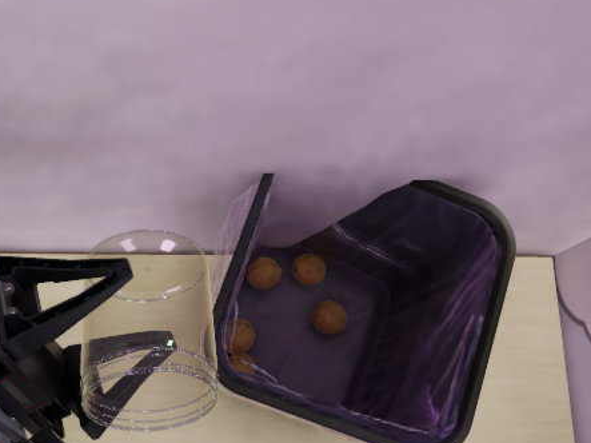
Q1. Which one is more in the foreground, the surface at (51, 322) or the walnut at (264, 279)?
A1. surface at (51, 322)

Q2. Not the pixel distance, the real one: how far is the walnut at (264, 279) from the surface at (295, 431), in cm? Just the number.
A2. 17

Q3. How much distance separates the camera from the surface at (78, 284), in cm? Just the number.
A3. 85

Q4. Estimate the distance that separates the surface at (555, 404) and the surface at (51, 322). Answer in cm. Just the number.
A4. 67

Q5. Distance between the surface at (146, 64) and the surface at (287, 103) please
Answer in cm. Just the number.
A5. 10

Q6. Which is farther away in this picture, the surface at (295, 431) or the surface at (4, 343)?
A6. surface at (295, 431)

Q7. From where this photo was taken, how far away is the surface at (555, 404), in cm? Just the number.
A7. 92

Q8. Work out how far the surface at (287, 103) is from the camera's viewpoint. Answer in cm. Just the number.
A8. 50

